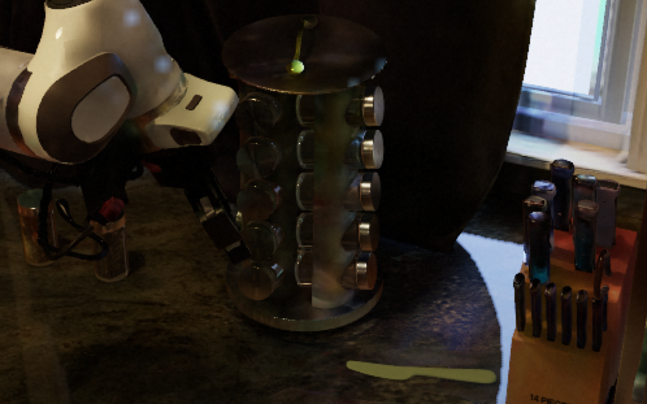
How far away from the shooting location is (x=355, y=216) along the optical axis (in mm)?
1756

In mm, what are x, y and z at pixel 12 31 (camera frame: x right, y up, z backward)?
(-429, 235, -2074)

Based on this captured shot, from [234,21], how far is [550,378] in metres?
0.637

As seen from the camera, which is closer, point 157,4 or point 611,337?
point 611,337

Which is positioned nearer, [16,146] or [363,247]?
[16,146]

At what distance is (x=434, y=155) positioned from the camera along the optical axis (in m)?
1.967

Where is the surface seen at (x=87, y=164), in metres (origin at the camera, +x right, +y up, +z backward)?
(-0.237, 0.038, -1.513)

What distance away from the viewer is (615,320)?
1595 mm

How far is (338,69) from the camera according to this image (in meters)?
1.652

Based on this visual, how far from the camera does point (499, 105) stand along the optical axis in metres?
1.930

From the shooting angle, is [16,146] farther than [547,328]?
No

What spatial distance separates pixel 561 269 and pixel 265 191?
1.134 feet

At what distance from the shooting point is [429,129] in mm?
1959

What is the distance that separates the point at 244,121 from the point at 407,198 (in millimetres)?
399

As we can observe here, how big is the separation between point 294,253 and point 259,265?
0.168 feet

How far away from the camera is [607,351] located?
5.262ft

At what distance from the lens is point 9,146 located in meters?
1.427

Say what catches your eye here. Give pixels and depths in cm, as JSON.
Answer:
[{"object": "light green knife", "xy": [480, 378], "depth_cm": 173.1}, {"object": "wooden knife block", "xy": [554, 309], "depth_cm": 156.5}, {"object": "spice jar", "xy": [365, 103], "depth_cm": 165.0}]
